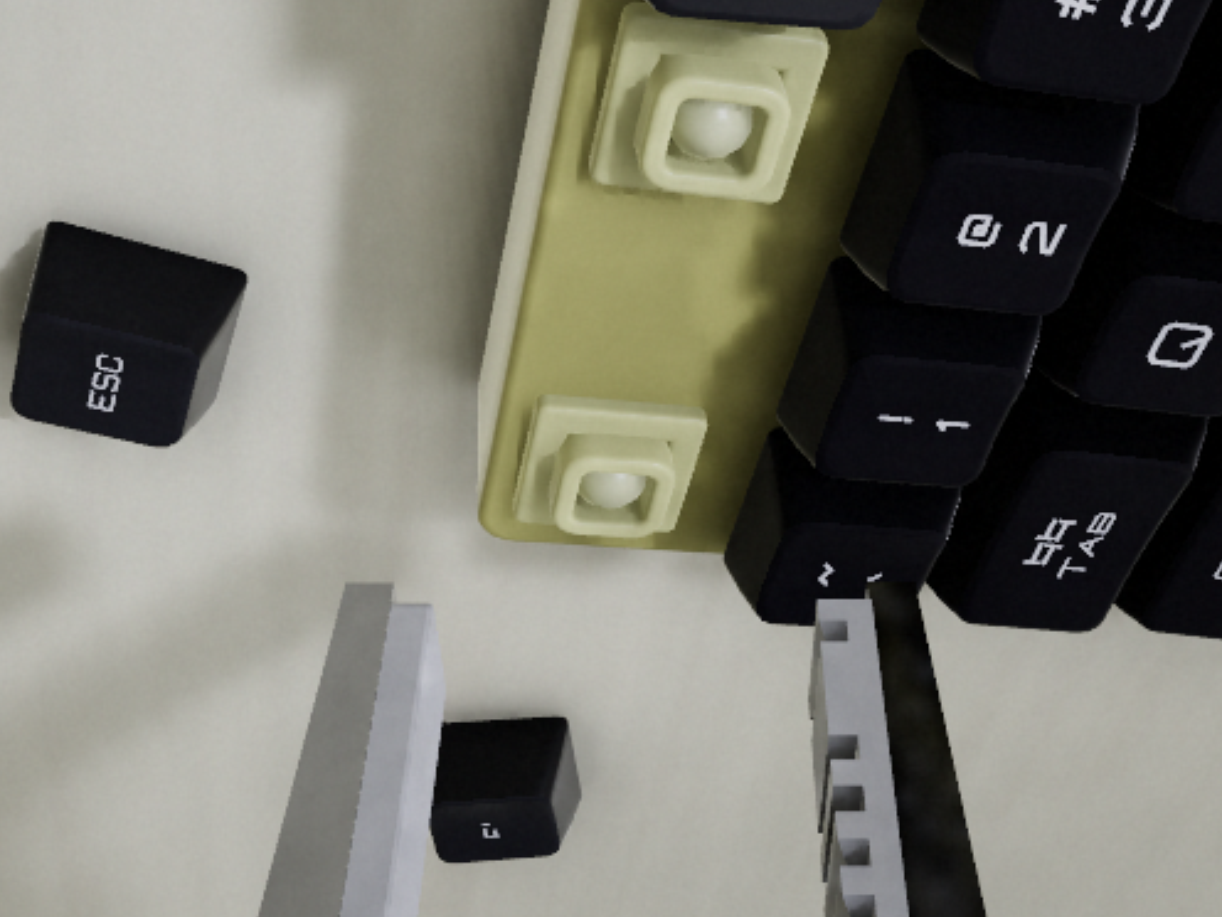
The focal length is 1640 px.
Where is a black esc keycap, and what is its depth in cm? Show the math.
Location: (94, 297)
Edges: (25, 315), (223, 368)
Apparent span = √((223 - 25)² + (368 - 315)²) = 205 px
Real span ≈ 1.9 cm
Depth = focal length · real span / apparent span = 1640 · 1.9 / 205 = 15.2 cm
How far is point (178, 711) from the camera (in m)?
0.197
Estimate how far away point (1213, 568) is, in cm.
14.9
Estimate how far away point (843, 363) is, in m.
0.126
